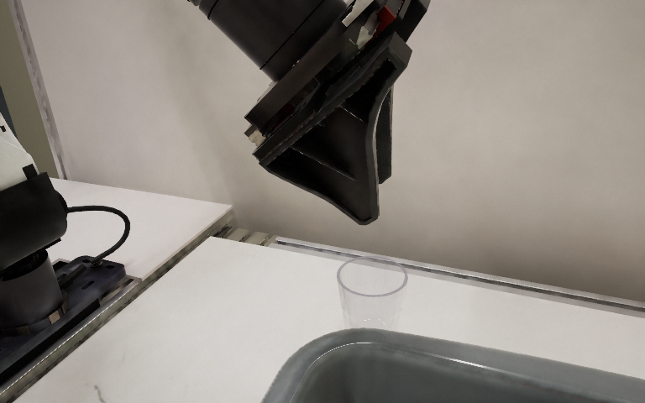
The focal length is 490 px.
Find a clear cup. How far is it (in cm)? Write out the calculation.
Pixel: (384, 287)
Edges: (338, 291), (404, 294)
Size in the image = sqrt((404 - 338)^2 + (294 - 291)^2) = 66 px
True size ≈ 5.9 cm
Depth = focal length * true size / size in the image = 490 * 5.9 / 66 = 43.8 cm
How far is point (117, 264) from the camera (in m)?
0.56
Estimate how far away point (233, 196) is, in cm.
71.7
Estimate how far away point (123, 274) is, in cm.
55.3
